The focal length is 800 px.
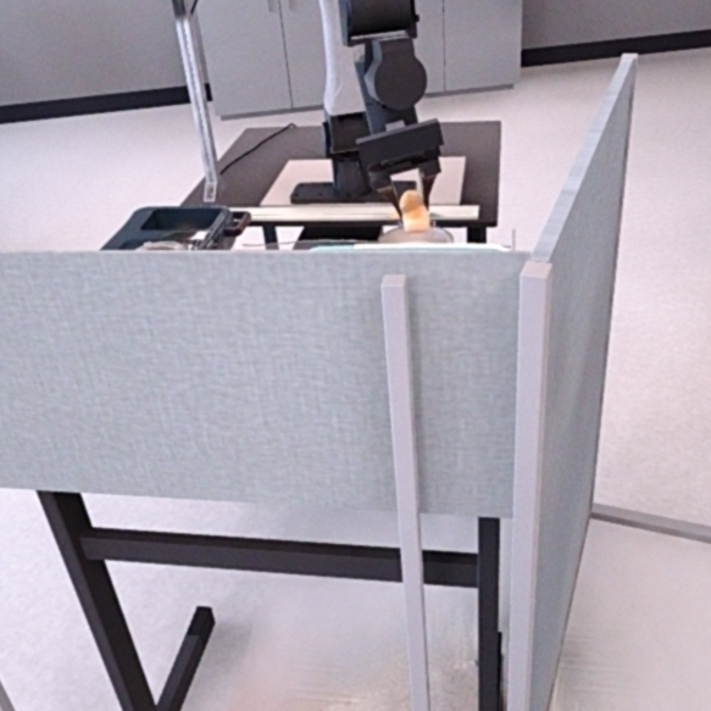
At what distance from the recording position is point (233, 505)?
175.2 cm

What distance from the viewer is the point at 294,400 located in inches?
30.46

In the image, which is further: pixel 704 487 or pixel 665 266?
pixel 665 266

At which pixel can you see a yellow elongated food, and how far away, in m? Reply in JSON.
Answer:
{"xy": [409, 210], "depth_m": 0.995}

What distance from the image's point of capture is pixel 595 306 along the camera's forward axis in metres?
1.109

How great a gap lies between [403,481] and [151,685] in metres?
0.860

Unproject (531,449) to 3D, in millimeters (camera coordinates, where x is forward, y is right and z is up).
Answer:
(721, 158, -84)

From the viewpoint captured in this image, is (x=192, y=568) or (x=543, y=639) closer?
(x=543, y=639)

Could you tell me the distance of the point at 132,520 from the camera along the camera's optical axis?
68.53 inches

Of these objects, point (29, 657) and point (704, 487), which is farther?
point (704, 487)

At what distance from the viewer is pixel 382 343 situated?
72.0 centimetres

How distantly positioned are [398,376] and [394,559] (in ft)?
1.035

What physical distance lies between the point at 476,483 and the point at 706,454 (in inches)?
46.10

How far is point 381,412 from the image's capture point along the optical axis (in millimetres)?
765

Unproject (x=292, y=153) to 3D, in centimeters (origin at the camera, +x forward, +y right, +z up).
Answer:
(151.2, -12.1, 38.6)

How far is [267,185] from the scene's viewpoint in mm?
1379

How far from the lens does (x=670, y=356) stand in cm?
207.7

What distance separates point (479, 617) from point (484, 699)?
0.515ft
